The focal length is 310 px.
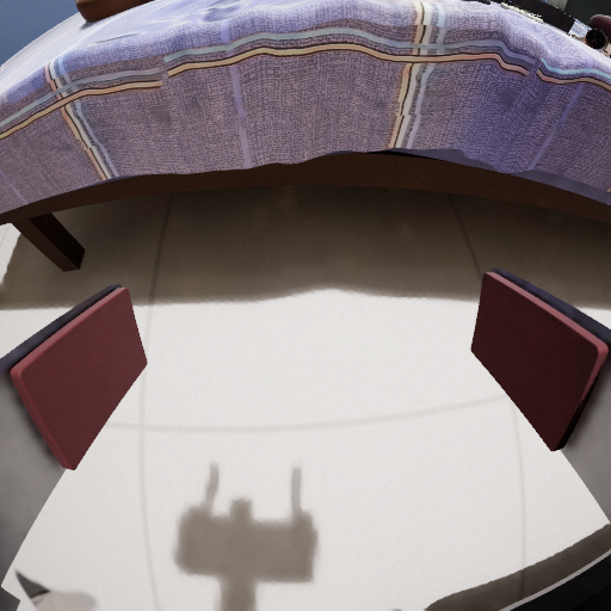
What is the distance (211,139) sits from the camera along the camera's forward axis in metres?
0.25

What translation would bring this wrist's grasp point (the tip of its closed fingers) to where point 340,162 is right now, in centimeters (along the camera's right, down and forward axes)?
(3.7, -15.7, 23.6)

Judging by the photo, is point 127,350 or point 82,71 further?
point 82,71

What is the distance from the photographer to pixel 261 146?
264mm

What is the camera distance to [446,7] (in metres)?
0.15

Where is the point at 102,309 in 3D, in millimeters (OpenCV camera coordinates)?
(-46, 1, 60)

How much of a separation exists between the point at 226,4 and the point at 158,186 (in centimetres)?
22.8

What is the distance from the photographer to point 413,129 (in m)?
0.26

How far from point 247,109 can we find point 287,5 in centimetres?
9.6

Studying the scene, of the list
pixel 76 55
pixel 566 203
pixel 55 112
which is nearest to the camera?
pixel 76 55

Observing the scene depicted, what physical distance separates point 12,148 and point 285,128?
30.2cm

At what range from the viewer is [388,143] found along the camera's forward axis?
27.7 centimetres

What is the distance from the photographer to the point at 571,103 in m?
0.18

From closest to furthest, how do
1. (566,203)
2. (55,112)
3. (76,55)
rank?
1. (76,55)
2. (55,112)
3. (566,203)

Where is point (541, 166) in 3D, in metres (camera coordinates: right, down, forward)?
(0.262, -0.155, 0.257)

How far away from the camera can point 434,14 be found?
151 millimetres

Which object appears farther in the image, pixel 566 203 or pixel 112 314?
pixel 566 203

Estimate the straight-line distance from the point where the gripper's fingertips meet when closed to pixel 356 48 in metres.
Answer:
0.23

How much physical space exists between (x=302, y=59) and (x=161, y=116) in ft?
0.43

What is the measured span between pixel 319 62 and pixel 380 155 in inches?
5.21

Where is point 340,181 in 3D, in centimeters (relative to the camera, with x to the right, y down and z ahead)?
(4.0, -14.1, 33.9)

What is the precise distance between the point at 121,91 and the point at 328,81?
0.17 meters

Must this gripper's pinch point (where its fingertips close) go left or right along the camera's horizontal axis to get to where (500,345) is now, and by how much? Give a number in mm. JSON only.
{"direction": "right", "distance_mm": 46}

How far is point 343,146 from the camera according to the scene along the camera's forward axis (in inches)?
10.78

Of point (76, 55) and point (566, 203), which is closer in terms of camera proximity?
point (76, 55)

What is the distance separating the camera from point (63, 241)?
488 mm

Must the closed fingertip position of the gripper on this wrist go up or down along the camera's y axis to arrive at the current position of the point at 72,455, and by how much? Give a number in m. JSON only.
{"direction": "down", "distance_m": 0.025}
